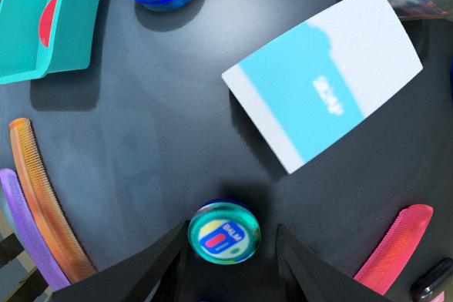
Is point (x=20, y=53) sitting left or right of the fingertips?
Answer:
Left for point (x=20, y=53).
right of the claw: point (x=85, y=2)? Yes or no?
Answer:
no
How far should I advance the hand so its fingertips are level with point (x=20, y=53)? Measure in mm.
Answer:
Something like 8 mm.
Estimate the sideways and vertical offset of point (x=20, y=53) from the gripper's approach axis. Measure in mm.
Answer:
Move the gripper 132 mm to the left and 104 mm up.
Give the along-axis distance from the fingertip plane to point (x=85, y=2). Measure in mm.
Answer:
Approx. 13 mm.
